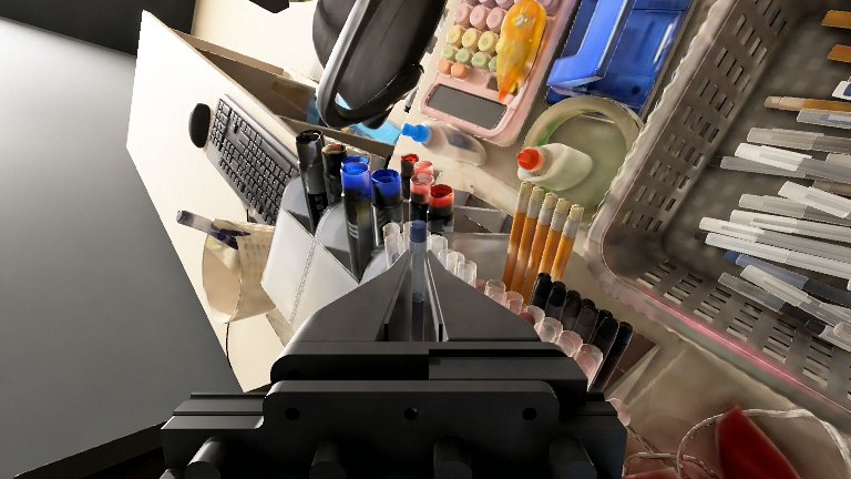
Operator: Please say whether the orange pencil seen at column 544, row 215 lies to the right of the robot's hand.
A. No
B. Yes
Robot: B
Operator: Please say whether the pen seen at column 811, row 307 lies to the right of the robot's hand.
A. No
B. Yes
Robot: B
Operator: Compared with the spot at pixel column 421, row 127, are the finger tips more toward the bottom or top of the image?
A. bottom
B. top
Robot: A
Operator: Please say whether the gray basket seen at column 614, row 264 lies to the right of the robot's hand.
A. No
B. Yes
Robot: B
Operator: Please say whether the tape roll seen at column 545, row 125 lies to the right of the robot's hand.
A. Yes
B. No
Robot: A
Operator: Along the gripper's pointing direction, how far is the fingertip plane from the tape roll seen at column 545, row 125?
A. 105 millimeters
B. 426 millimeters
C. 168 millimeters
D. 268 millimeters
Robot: C
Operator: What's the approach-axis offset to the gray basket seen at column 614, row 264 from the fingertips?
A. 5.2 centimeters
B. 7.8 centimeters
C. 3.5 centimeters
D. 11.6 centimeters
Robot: B
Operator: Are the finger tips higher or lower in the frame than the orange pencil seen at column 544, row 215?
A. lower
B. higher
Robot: A
